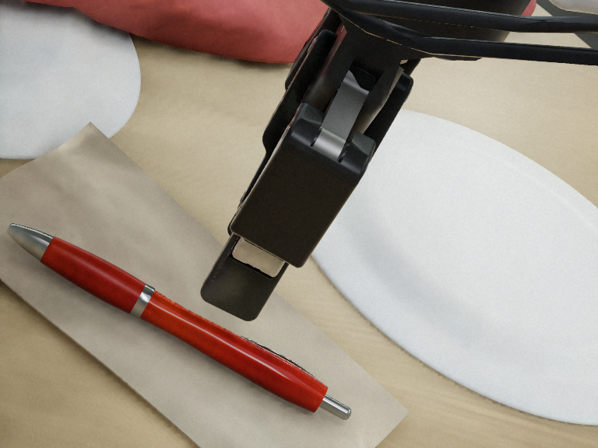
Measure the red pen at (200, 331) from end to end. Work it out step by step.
Actual span ≈ 13.8 cm
Opposite edges: (8, 227), (351, 414)
Span in pixels = √((351 − 8)² + (414 − 227)²) = 391 px
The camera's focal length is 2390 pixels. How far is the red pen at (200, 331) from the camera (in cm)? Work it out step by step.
Depth = focal length × actual span / span in pixels = 2390 × 13.8 / 391 = 84.4 cm
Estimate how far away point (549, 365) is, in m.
0.945
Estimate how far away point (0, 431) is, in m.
0.776
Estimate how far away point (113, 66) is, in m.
0.971
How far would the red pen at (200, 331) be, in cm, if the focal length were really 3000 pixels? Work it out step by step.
Depth = focal length × actual span / span in pixels = 3000 × 13.8 / 391 = 105.9 cm
